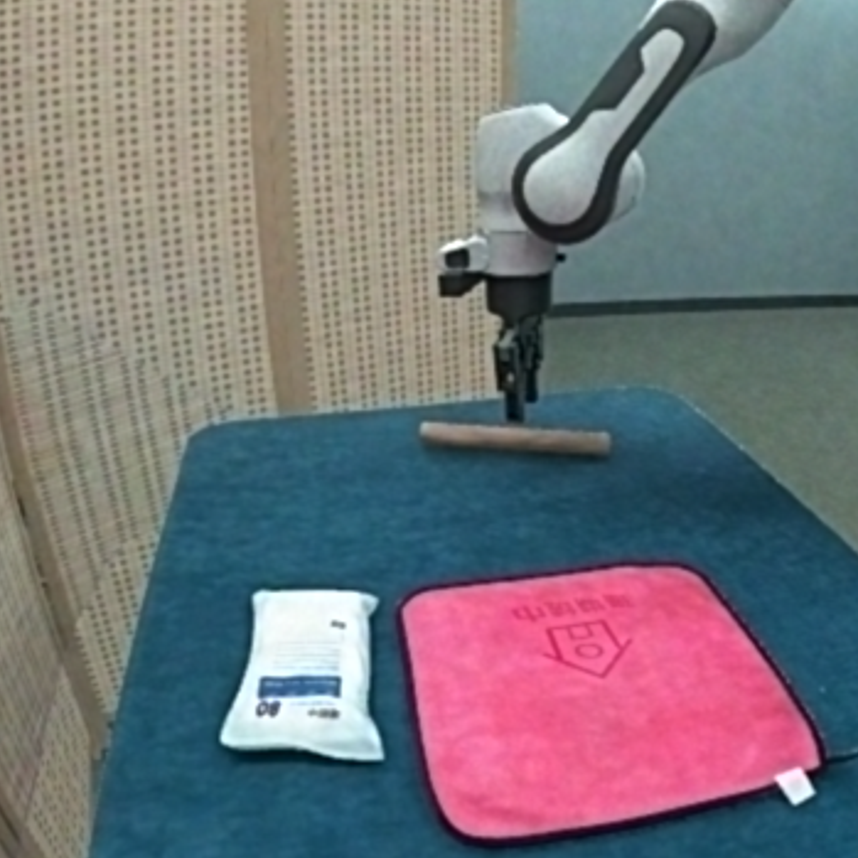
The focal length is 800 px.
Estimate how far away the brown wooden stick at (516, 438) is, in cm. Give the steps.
Actual span ~ 23.3 cm
Edge pixels: (420, 432), (609, 444)
Apparent span = sqrt((609 - 420)**2 + (444 - 432)**2) = 189 px
Depth = focal length * actual span / apparent span = 800 * 23.3 / 189 = 98.6 cm
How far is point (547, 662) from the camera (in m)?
0.61
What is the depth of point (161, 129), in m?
1.12
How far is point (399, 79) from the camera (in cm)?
134.2
